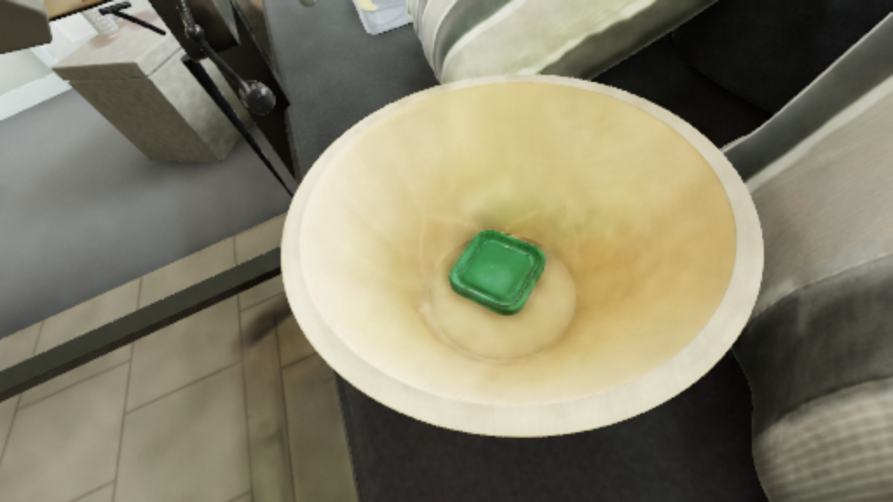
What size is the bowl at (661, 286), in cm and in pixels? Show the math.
Real size: about 29.1 cm
Edge pixels: (281, 256), (763, 256)
Size in the image = 763 - 281 = 482 px
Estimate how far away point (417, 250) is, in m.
0.380
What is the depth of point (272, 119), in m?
0.676
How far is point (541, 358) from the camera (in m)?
0.313
